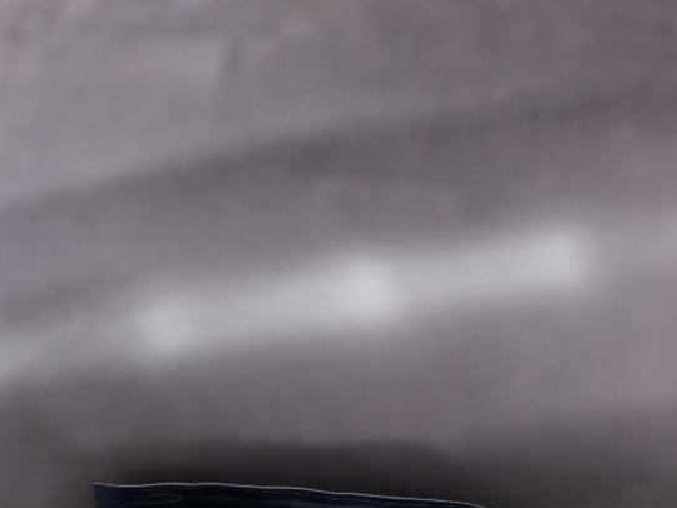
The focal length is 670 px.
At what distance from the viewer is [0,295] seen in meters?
0.084

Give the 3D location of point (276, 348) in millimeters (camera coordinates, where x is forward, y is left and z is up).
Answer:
(88, 8, -13)

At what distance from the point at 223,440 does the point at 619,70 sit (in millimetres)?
76

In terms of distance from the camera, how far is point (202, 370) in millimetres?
88

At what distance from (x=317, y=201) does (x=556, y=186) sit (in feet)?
0.106

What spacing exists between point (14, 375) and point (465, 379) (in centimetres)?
6.4

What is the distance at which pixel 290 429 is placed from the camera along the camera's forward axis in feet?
0.294

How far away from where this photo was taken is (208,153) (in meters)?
0.084

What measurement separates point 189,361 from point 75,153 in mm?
32

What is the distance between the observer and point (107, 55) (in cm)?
8.1

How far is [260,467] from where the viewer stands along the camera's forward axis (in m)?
0.090

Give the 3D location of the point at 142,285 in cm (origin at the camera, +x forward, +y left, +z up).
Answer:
(8.5, 2.6, -0.4)

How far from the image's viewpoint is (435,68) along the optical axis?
0.277ft

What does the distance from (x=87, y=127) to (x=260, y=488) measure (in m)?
0.051

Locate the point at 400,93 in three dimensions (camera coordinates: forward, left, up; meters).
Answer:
(0.085, -0.008, 0.021)

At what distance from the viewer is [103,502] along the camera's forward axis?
7.9cm

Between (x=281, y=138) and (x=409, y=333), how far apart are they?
0.101 ft

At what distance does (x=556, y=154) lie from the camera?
87 millimetres
